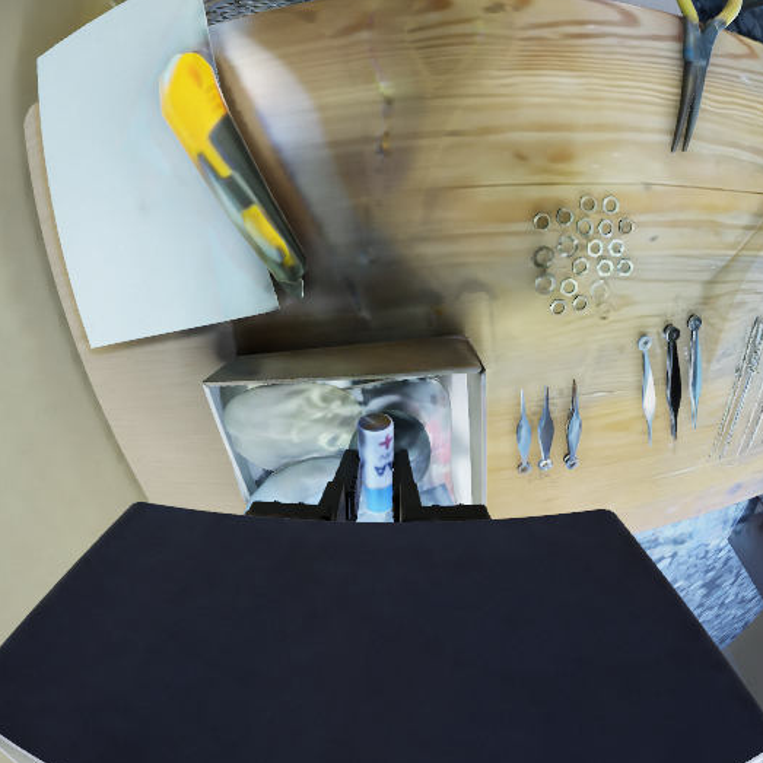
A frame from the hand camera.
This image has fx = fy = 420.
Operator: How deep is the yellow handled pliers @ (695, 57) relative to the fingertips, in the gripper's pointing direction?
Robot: About 0.8 inches along the axis.
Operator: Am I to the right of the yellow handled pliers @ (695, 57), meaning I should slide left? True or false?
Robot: false
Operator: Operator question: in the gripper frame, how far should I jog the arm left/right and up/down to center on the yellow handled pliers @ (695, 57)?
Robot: Move the gripper 7.2 inches right and 8.7 inches up.
